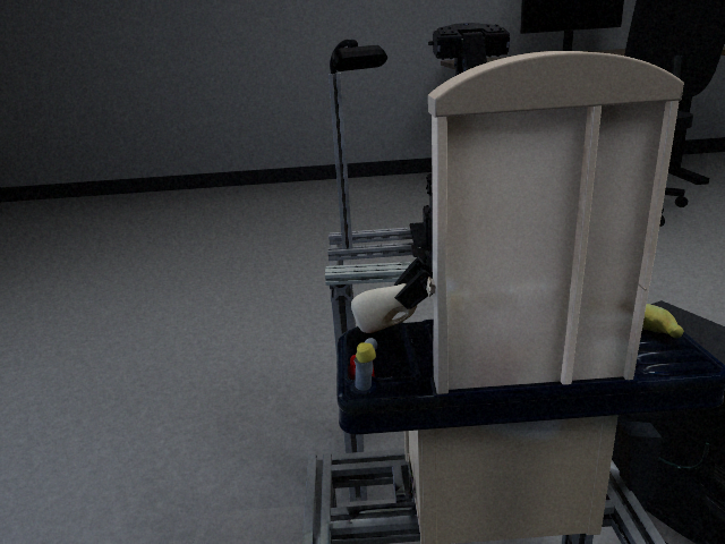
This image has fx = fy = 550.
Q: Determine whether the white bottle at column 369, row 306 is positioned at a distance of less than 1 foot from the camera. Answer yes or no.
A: no
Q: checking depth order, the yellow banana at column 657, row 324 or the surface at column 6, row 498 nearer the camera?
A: yellow banana at column 657, row 324
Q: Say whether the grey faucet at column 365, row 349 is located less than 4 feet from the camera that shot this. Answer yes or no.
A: yes
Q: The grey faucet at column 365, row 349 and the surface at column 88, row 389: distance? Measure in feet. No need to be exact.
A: 4
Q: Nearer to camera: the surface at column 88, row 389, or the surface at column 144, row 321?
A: surface at column 88, row 389
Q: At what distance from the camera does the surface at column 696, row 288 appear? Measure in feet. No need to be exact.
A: 7
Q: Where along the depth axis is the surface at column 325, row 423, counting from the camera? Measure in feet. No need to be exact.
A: 5
